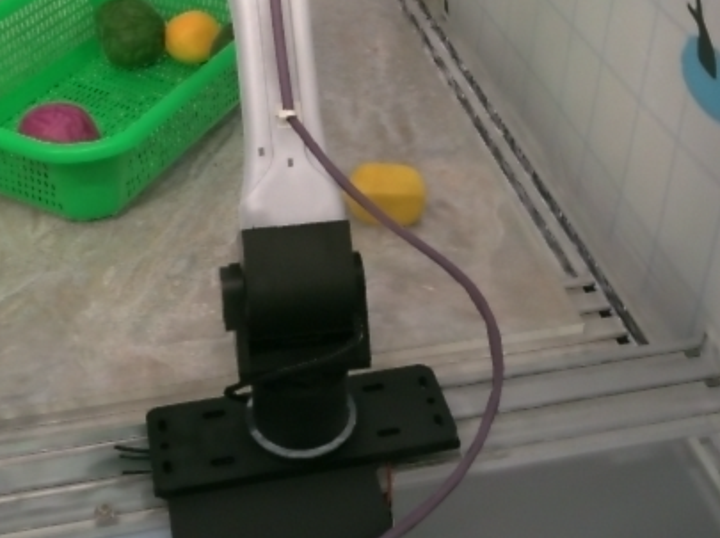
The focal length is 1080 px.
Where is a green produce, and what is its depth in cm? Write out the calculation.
Pixel: (134, 15)
Edge pixels: (96, 30), (165, 30)
Size in pixels = 165 - 96 = 69 px
True size ≈ 7.6 cm
Distance from the camera = focal length × true size / size in pixels = 1080 × 7.6 / 69 = 119.0 cm
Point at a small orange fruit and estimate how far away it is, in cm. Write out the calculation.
Pixel: (191, 31)
Edge pixels: (179, 60), (200, 10)
Size in pixels = √((200 - 179)² + (60 - 10)²) = 54 px
True size ≈ 5.6 cm
Distance from the camera = focal length × true size / size in pixels = 1080 × 5.6 / 54 = 112.0 cm
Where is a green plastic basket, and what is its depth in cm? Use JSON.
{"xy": [104, 187], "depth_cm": 89.3}
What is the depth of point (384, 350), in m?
0.80
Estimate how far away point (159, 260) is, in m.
0.89
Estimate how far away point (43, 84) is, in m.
1.11
